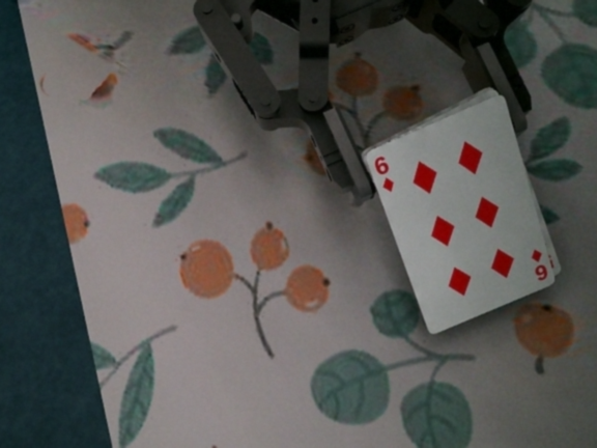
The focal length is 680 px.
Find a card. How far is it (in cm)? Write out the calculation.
Location: (453, 203)
Edge pixels: (395, 240), (530, 190)
Apparent size = √((530 − 395)² + (240 − 190)²) = 144 px
Actual size ≈ 5.7 cm
Depth = focal length × actual size / apparent size = 680 × 5.7 / 144 = 26.9 cm
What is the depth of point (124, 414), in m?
0.320
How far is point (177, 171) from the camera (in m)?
0.353
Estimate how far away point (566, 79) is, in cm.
33.0
